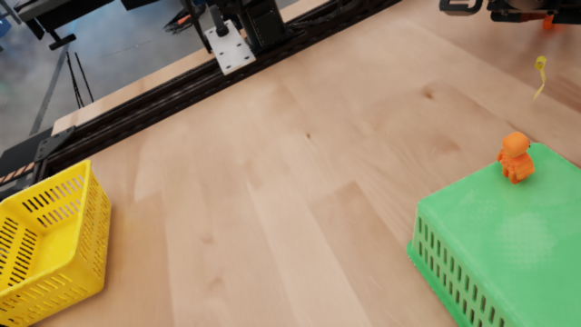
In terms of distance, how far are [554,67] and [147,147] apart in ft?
1.562

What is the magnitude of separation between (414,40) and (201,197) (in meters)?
0.322

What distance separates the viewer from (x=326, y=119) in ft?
1.513

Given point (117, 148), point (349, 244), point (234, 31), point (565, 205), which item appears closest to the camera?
point (565, 205)

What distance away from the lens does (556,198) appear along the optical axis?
233 millimetres

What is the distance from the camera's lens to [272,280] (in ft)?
1.090

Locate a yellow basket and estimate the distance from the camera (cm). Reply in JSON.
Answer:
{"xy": [72, 260], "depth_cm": 34.4}

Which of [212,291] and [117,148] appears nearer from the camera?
[212,291]

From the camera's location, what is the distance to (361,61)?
0.523 meters

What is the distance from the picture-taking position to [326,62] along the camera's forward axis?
21.74 inches

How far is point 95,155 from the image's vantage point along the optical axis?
0.588m

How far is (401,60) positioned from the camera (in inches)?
19.43

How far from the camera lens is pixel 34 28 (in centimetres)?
88.4

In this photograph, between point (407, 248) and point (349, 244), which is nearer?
point (407, 248)

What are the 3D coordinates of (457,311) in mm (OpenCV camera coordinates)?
(105, 93, 262)

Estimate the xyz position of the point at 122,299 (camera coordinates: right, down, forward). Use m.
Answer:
(-0.152, 0.123, 0.374)

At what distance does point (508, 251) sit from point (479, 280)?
0.075ft

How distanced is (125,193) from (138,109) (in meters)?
0.186
